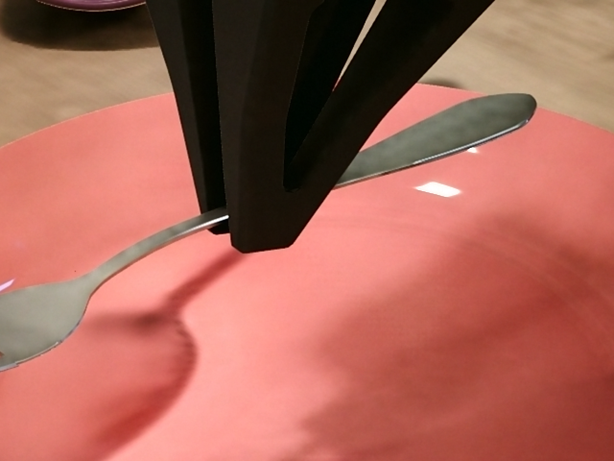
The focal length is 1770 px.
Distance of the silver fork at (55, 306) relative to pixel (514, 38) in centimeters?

Approximately 25 centimeters.

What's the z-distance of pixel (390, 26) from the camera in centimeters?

Approximately 35 centimeters.

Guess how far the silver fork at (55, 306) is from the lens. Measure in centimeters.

Approximately 33 centimeters.

